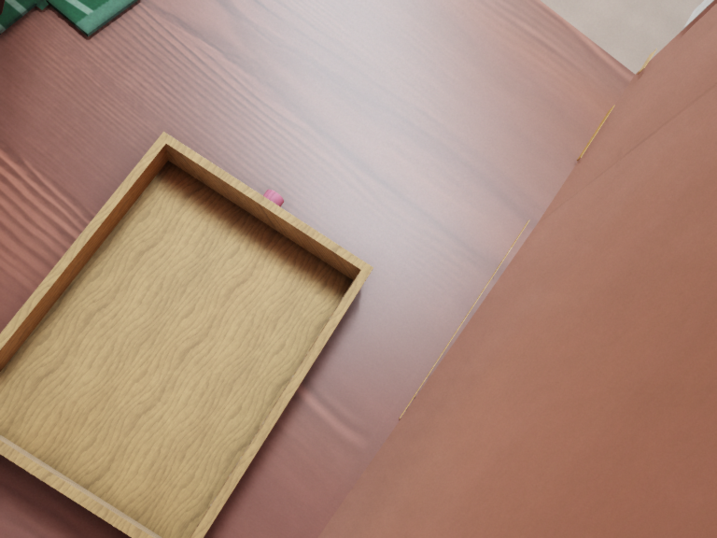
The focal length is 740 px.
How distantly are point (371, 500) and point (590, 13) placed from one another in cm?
152.3

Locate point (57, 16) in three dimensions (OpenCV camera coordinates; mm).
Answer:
(-274, -230, 674)

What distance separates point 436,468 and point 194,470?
9.65 inches

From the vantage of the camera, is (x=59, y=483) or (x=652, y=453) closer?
(x=652, y=453)

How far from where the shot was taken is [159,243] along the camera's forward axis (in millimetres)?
632

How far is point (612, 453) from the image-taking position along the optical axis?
24.3 cm

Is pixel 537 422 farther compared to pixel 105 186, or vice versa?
pixel 105 186

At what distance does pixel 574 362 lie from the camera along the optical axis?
0.34 m

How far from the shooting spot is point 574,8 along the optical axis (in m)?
1.72

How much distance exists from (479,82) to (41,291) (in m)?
0.45

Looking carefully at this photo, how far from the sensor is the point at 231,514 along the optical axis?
1.936 ft

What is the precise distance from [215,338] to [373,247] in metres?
0.16

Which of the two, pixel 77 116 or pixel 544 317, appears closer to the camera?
pixel 544 317

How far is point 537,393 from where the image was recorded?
35.6 cm

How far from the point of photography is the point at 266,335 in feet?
2.06

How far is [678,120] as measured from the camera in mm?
490

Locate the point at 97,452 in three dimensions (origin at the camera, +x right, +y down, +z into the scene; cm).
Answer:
(-20.4, 14.3, 57.9)

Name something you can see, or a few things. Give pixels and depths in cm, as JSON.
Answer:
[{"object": "box", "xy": [112, 349], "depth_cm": 60.1}]
